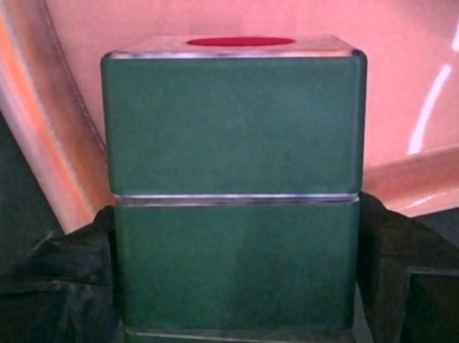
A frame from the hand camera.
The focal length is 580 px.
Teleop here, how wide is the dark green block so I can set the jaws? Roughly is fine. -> 4 centimeters
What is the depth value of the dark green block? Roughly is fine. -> 8 centimeters
